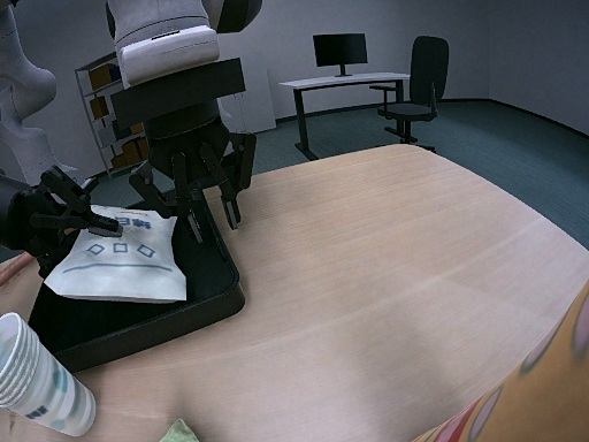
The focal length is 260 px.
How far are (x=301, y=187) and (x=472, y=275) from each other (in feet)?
0.915

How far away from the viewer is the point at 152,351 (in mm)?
194

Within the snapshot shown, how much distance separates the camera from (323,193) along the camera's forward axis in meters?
0.384

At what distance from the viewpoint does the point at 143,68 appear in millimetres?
120

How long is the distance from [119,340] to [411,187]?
0.410 meters

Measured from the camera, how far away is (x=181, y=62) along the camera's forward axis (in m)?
0.130

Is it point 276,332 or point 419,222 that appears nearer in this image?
point 276,332

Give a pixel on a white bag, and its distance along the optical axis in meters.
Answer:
(145, 253), 0.230 meters

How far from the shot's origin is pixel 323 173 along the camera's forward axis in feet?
1.459

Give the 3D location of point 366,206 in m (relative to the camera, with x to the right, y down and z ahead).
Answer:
(0.096, -0.019, 0.340)

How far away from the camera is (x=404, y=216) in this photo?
30.9cm

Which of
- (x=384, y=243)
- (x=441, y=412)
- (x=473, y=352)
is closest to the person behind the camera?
(x=441, y=412)

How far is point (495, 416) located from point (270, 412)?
155 mm

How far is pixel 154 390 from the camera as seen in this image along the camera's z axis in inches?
6.35

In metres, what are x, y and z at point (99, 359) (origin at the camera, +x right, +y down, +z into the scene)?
(-0.183, 0.130, 0.173)

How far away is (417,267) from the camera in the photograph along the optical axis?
0.238 m

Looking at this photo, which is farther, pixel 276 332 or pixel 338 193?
pixel 338 193

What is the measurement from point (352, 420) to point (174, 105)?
237mm
